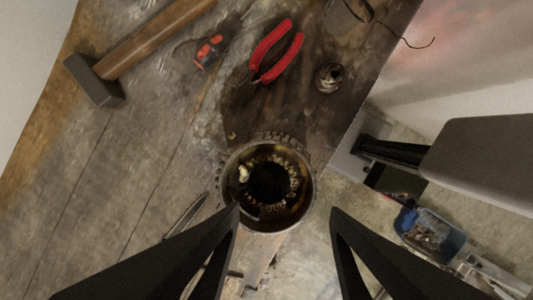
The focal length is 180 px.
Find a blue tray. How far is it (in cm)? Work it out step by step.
Position in the image: (425, 222)
Edges: (418, 252), (441, 216)
Span in the image = sqrt((441 - 418)^2 + (252 - 216)^2) = 43 px
True span: about 32.3 cm
Depth = focal length * true span / span in the image = 180 * 32.3 / 43 = 135.2 cm
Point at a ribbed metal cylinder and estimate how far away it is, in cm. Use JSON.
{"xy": [284, 212], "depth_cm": 27.3}
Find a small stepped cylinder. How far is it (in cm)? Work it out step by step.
Position in the image: (327, 83)
Edges: (318, 88), (342, 65)
Span in the image = sqrt((342 - 318)^2 + (88 - 65)^2) = 33 px
True span: about 5.7 cm
Depth = focal length * true span / span in the image = 180 * 5.7 / 33 = 31.1 cm
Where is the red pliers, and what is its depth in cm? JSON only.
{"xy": [262, 47], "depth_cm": 31.9}
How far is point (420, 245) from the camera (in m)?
1.474
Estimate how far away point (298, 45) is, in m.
0.320
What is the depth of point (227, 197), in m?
0.259
